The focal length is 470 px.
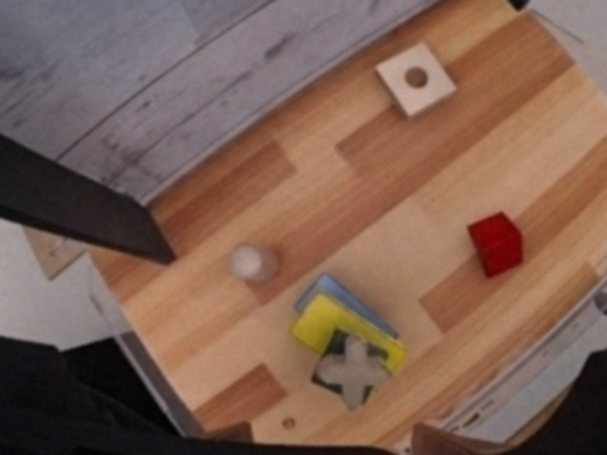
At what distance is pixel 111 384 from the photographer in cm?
51.7

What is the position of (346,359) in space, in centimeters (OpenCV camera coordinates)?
(1.8, 5.7, 19.6)

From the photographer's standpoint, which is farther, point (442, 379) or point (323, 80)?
point (323, 80)

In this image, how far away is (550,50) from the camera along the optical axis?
32.1 centimetres

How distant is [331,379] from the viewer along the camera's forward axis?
0.20 metres

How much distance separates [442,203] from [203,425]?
22.7 centimetres

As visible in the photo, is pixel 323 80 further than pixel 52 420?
Yes

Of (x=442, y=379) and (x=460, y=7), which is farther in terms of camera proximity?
(x=460, y=7)

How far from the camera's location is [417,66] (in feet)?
1.03

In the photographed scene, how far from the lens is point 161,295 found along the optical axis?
0.32 meters

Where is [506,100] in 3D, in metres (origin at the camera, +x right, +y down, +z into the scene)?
(0.150, -0.093, 0.319)

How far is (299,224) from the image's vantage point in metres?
0.32

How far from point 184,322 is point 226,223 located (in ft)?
0.25

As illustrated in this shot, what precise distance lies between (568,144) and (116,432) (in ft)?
1.17

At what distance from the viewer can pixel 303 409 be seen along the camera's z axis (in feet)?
1.00

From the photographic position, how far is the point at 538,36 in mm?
323

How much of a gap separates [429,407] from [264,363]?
0.12 m
